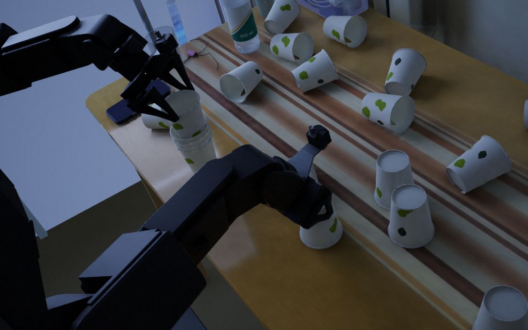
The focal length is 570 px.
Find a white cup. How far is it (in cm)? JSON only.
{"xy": [179, 140], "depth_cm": 104.0}
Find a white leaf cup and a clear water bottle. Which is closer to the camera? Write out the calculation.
White leaf cup: pixel (487, 158), depth ≈ 91.6 cm
Clear water bottle: pixel (240, 28), depth ≈ 133.6 cm
Depths: 91.6 < 133.6
Closer: white leaf cup
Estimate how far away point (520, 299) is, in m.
0.714
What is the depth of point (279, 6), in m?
1.403
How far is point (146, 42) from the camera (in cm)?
97.9
